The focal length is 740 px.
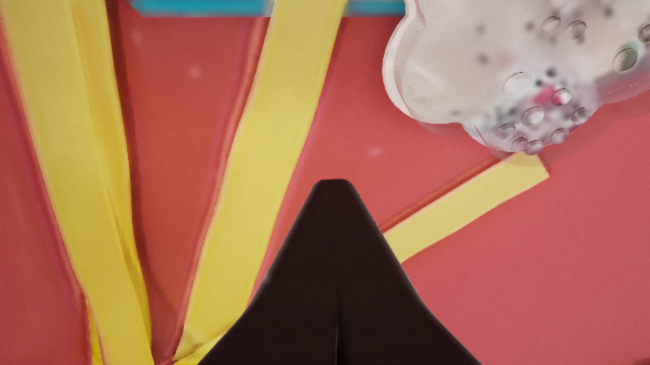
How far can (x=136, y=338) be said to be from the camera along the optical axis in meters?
0.242

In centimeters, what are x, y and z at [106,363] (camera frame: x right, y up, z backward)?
(-7.2, -6.0, -24.5)

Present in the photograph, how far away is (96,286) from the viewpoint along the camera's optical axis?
228 millimetres

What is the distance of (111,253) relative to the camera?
222 mm

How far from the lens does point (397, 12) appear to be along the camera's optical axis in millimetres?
193

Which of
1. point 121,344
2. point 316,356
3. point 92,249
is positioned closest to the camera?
point 316,356

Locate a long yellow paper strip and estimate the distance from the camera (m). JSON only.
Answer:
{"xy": [442, 210], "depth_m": 0.245}

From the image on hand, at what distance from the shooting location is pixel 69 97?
187mm

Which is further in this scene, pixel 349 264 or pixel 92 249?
pixel 92 249

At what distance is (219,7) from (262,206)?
0.226 ft

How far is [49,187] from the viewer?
20.3cm

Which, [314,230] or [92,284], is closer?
[314,230]

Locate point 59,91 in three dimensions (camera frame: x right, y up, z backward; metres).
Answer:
(-0.066, 0.023, -0.185)

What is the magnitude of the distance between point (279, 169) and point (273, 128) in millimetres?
16

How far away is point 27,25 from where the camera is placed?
0.173 m

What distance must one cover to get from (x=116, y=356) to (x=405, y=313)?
20.4 centimetres

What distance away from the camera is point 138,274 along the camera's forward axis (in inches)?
9.12

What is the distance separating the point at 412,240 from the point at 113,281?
0.098 m
